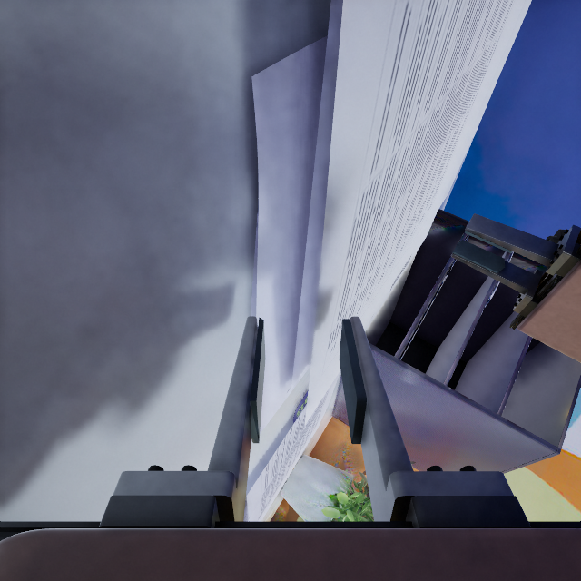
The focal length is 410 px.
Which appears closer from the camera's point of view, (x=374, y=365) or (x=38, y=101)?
(x=38, y=101)

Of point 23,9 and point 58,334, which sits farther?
point 58,334

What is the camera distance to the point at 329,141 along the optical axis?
0.513ft

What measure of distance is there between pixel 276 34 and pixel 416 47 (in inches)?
1.55

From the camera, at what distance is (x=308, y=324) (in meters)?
0.265

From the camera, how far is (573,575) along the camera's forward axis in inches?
2.95

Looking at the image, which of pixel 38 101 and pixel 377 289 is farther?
pixel 377 289

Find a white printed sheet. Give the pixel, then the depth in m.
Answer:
(388,97), 0.115 m

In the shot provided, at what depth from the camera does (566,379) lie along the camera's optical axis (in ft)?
1.735

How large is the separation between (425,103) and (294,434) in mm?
391

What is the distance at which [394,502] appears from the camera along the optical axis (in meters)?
0.093

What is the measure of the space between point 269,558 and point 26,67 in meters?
0.095

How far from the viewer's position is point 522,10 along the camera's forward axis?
26.2 centimetres

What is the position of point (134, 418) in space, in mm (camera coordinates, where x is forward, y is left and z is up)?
(152, 57, -47)

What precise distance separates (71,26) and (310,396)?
21.8 centimetres

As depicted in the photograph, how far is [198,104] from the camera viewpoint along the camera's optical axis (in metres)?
0.104

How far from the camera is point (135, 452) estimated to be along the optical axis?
166mm

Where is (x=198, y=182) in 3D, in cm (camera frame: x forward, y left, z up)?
(11.9, 2.6, 3.1)
